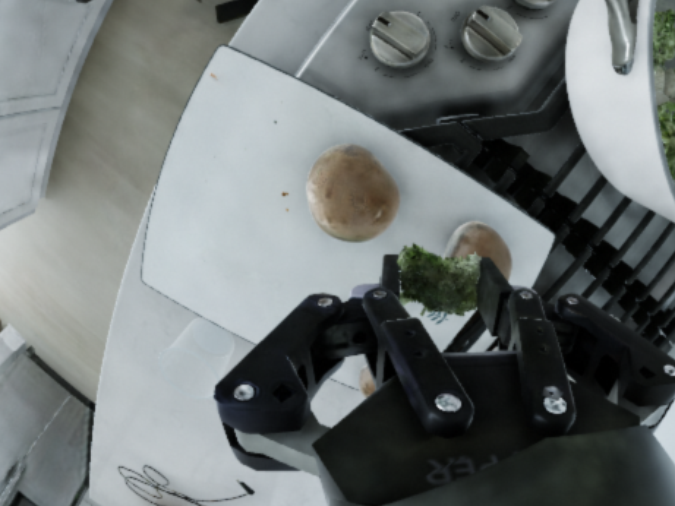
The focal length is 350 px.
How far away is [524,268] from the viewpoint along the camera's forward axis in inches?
9.91

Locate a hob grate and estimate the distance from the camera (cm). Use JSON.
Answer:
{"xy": [543, 119], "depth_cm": 21.2}

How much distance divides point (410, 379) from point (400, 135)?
0.182 m

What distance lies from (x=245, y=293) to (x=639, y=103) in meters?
0.296

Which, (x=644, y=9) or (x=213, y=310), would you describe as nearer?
(x=644, y=9)

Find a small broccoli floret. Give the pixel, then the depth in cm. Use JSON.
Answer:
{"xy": [438, 290], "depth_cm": 14.9}

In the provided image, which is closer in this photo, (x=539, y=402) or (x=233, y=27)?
(x=539, y=402)

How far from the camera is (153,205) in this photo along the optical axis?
0.262m

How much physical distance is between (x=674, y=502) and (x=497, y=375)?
0.205 ft

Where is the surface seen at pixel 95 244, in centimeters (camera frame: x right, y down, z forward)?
(-119.8, -2.9, 147.9)

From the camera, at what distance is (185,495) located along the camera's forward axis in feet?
1.935

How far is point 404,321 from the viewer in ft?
0.330

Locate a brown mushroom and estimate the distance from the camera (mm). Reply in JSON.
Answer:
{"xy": [338, 176], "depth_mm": 193}

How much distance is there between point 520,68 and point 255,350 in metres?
0.269

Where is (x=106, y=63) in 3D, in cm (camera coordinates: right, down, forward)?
(-99.5, -77.0, 112.5)

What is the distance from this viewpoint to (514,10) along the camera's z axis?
8.12 inches

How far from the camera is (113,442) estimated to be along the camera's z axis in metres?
0.540

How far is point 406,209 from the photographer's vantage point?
0.243 m

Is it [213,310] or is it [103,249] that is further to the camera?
[103,249]

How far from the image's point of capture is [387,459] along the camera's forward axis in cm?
6.4
